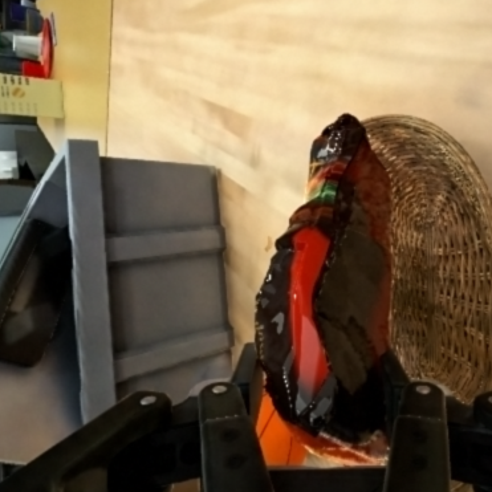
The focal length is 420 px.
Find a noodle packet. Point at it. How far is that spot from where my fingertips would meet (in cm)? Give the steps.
Where the fingertips would meet: at (317, 364), depth ≈ 16.6 cm
Noodle packet: at (340, 393), depth ≈ 12.5 cm
Forward = object depth - fingertip depth = 12.5 - 16.6 = -4.1 cm
Right of the fingertips ≈ 0.6 cm
Down from the fingertips ≈ -0.7 cm
Distance = √(forward² + right² + down²) = √((-4.1)² + 0.6² + (-0.7)²) = 4.2 cm
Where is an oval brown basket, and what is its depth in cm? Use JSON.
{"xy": [411, 146], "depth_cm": 24.8}
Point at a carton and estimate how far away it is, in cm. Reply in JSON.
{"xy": [11, 89], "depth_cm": 137.8}
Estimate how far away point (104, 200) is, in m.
0.44
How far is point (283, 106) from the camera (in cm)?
41.2
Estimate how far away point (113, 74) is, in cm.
92.6
